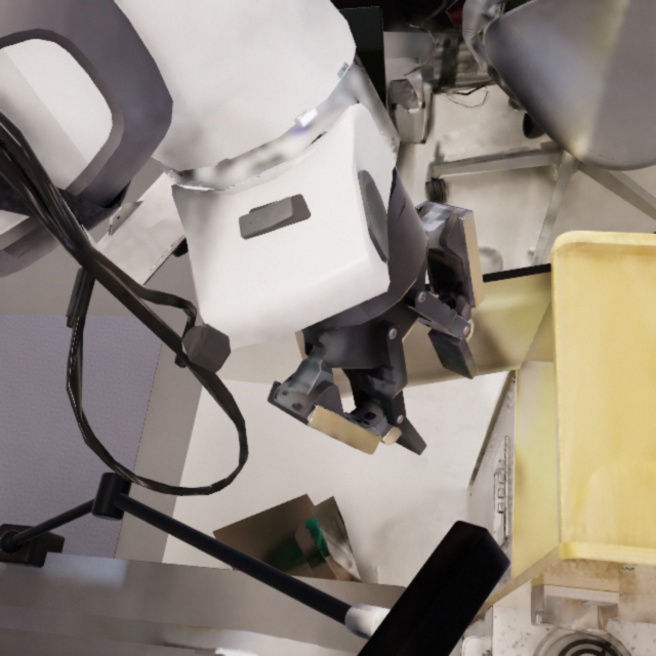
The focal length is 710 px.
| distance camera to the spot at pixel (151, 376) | 1.733 metres. |
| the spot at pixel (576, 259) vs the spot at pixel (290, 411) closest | The spot at pixel (290, 411). |
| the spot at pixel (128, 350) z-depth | 1.770 metres. |
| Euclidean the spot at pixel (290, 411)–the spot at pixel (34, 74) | 0.190 metres. |
